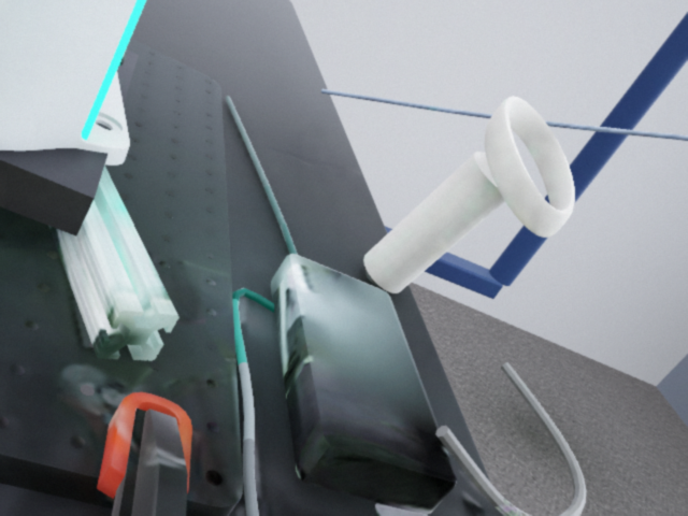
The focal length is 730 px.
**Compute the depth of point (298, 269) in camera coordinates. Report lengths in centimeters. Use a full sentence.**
The image puts point (298, 269) at a depth of 40.3 cm.

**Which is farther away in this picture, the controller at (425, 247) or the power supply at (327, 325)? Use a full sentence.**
Of the two, the controller at (425, 247) and the power supply at (327, 325), the farther is the controller.

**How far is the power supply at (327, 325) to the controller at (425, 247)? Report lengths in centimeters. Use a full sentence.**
The real-world distance between the power supply at (327, 325) and the controller at (425, 247) is approximately 12.8 cm.

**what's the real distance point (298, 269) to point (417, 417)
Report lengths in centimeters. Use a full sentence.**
Point (298, 269) and point (417, 417) sit about 10.8 cm from each other.

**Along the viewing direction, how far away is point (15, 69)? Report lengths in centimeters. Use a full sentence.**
Measured from the camera, point (15, 69) is 27.5 cm away.

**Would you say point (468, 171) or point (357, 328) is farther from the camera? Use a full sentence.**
Between point (468, 171) and point (357, 328), the one lying at greater depth is point (468, 171).

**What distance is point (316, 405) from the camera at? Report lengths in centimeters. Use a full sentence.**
From the viewpoint of this photo, point (316, 405) is 31.5 cm away.

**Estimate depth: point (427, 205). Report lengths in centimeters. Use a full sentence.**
Point (427, 205) is at a depth of 47.2 cm.

